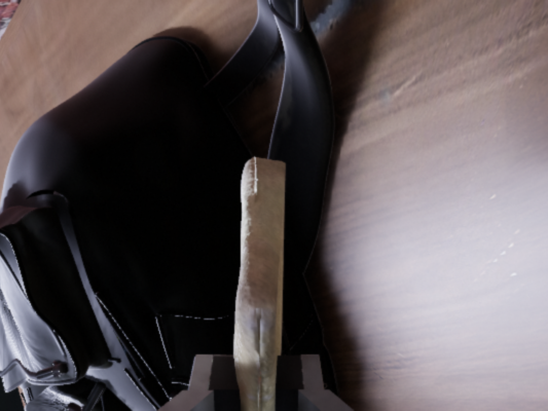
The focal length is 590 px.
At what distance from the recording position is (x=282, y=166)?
211mm

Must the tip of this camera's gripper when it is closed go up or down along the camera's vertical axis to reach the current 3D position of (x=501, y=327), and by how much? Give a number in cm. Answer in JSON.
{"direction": "down", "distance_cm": 2.5}

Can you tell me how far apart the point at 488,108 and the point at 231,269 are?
0.19m

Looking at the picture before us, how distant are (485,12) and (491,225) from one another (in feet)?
0.38

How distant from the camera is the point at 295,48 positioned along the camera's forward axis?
34.2 cm

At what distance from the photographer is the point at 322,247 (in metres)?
0.44

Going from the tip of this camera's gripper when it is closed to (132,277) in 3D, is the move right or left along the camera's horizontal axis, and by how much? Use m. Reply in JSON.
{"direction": "left", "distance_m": 0.087}

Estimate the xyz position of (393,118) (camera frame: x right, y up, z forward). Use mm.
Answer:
(75, 55, 371)

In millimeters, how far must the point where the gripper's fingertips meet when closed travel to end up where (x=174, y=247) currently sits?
232

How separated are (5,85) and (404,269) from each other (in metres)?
0.71

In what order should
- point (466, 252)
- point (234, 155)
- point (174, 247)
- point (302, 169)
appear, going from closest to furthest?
point (466, 252)
point (174, 247)
point (302, 169)
point (234, 155)

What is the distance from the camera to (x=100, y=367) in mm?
412

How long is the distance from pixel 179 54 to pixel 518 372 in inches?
13.31

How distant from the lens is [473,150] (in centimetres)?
33.6

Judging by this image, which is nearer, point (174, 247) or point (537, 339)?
point (537, 339)

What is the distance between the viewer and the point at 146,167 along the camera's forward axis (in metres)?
0.39

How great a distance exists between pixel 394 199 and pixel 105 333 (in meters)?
0.21

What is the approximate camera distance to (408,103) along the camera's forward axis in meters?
0.36

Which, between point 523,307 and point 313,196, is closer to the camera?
point 523,307

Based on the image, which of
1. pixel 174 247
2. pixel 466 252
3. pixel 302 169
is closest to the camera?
pixel 466 252

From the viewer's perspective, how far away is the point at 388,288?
1.323 ft

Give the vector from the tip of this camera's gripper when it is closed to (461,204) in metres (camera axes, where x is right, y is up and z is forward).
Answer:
(0.115, 0.047, 0.184)

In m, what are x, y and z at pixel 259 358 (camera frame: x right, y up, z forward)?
(-0.003, -0.034, 0.130)

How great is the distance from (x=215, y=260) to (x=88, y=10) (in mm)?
379

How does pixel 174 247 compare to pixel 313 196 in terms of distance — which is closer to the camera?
pixel 174 247

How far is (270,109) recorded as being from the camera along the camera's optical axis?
17.83 inches

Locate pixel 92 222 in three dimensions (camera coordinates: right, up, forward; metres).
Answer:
(-0.117, -0.011, 0.377)
